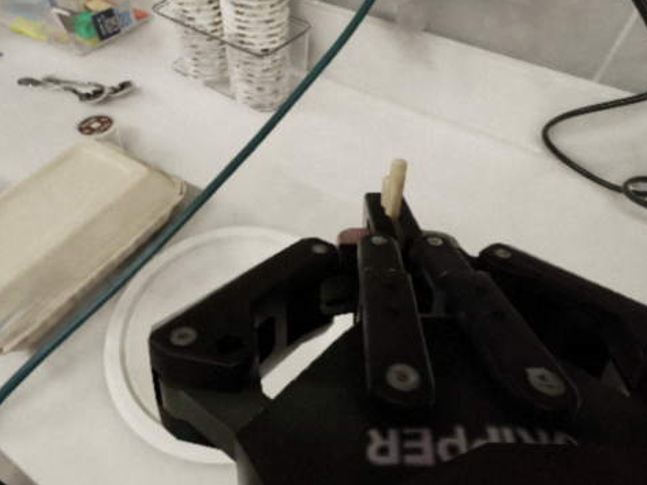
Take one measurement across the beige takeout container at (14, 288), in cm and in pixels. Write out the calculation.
Real span ~ 12.5 cm
Edges: (1, 193), (91, 290)
Span in the image = sqrt((91 - 1)**2 + (290 - 193)**2) = 132 px
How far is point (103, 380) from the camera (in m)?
0.375
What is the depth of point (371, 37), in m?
0.595
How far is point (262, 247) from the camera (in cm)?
45.3
